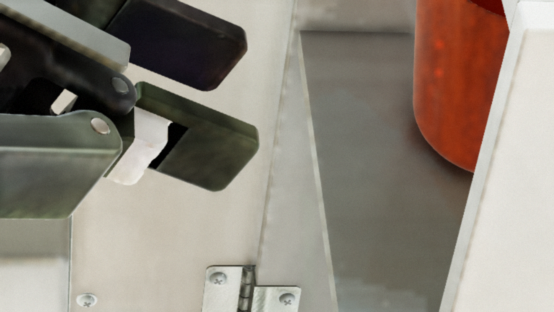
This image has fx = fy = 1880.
Say which is more distant from the camera: the spot at pixel (63,196) or the spot at pixel (148,310).
The spot at pixel (148,310).
How far is the spot at pixel (281,191) to the spot at pixel (63,196)?
~12.7 inches.
What's the camera's distance to the spot at pixel (423,275)?
~24.6 inches.
Looking at this photo, would you say the spot at pixel (386,138) is nearer to the camera than the spot at pixel (94,274)?
Yep.
